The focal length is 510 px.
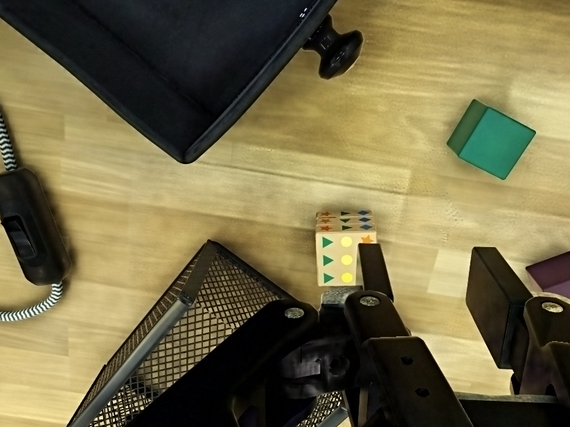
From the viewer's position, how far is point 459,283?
0.915 ft

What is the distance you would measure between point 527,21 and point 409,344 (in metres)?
0.194

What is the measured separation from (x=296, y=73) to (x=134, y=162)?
9.5 cm

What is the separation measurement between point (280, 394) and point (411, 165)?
0.537 feet

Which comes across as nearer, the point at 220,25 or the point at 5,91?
the point at 220,25

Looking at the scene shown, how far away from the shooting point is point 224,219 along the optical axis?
0.275m

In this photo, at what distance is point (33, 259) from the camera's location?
0.886 feet

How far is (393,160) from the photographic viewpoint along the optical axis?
0.843 feet

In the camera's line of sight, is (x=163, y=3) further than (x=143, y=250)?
No

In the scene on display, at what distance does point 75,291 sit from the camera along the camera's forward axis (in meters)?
0.297

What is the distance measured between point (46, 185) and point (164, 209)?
63mm

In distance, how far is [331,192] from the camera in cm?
26.5

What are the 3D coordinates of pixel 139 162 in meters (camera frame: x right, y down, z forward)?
(-0.075, -0.026, 0.267)

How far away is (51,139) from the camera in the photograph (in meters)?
0.266

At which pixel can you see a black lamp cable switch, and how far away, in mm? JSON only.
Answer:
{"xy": [37, 257], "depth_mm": 270}

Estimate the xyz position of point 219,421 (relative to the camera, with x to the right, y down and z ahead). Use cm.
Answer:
(-1.1, 3.5, 8.5)

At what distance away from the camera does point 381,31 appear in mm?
236

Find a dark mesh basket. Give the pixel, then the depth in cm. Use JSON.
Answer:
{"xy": [146, 343], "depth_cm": 23.2}

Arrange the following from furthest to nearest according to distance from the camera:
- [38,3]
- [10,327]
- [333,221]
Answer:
[10,327] → [333,221] → [38,3]
